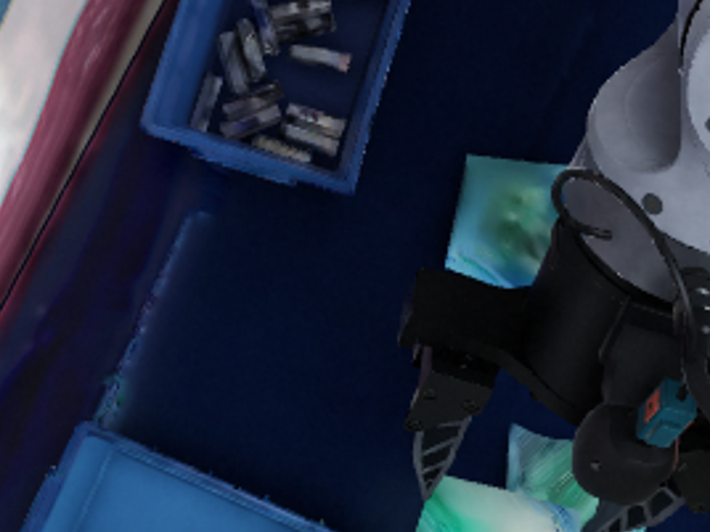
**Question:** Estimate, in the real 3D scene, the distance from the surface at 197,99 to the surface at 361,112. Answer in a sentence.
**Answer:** The vector from the surface at 197,99 to the surface at 361,112 has a length of 8.1 centimeters.

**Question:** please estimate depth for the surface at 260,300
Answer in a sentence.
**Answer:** From the viewpoint of this photo, the surface at 260,300 is 74.9 centimeters away.

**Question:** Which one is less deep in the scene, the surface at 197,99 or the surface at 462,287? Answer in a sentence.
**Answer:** From the camera's viewpoint, the closer of the surface at 197,99 and the surface at 462,287 is the surface at 462,287.

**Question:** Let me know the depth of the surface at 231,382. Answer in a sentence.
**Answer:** The picture puts the surface at 231,382 at a depth of 74.4 centimeters.

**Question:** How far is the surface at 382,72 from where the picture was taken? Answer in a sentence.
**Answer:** Looking through the camera, the surface at 382,72 is about 71.5 centimeters away.

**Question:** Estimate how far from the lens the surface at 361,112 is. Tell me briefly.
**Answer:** The surface at 361,112 sits 71.9 centimeters from the camera.

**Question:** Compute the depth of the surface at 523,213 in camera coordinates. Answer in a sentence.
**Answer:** The camera sees the surface at 523,213 at a depth of 75.2 centimeters.

